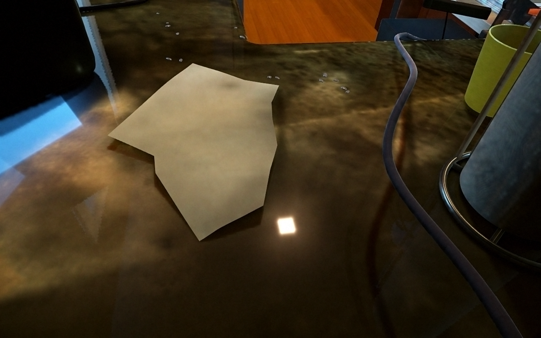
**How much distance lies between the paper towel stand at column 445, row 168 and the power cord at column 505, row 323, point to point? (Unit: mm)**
206

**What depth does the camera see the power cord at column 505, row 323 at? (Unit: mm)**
134

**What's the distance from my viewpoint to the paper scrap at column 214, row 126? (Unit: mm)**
333

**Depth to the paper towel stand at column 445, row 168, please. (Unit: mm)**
317

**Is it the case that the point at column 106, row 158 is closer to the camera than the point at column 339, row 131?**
yes

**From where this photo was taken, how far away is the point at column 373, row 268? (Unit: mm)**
248

